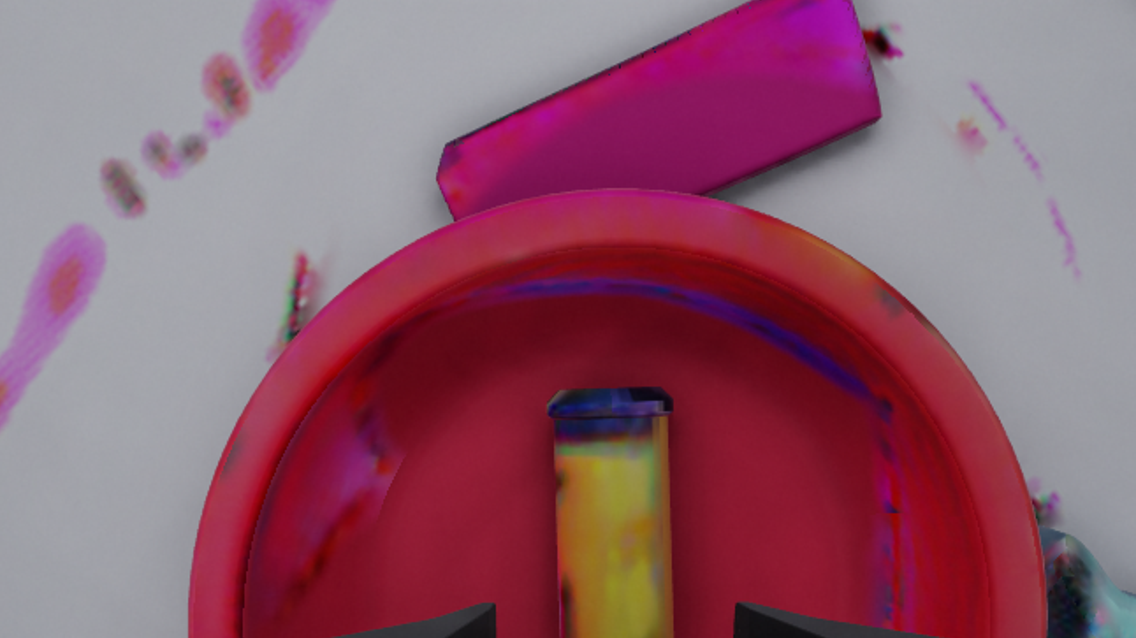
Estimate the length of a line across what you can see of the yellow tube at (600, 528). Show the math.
Physical size ≈ 2.6 cm
Endpoints: (557, 529), (669, 528)
Apparent size = √((669 - 557)² + (529 - 528)²) = 112 px
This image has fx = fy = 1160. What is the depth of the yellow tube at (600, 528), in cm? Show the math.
Depth = focal length × physical size / apparent size = 1160 × 2.6 / 112 = 26.9 cm
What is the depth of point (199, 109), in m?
0.299
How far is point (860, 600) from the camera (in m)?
0.292
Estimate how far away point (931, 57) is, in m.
0.294
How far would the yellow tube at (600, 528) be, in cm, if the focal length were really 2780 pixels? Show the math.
Depth = focal length × physical size / apparent size = 2780 × 2.6 / 112 = 64.5 cm
